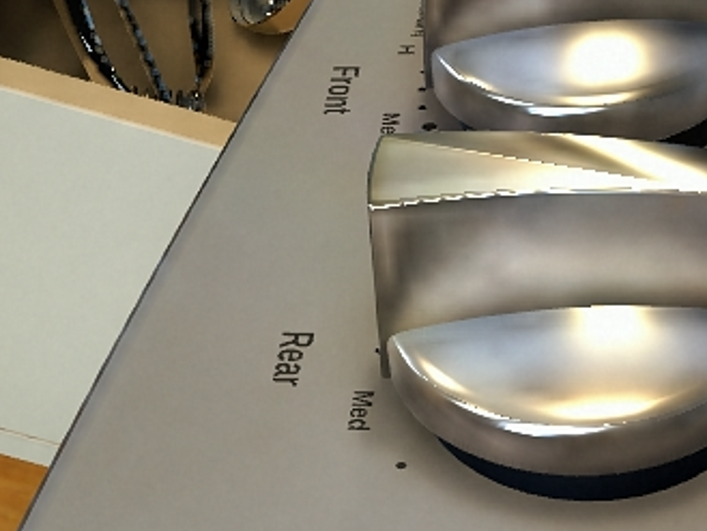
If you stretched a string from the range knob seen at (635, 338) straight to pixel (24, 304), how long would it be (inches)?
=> 9.8 in
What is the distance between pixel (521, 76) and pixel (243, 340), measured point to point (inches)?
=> 2.4 in
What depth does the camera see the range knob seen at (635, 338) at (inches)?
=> 9.0 in
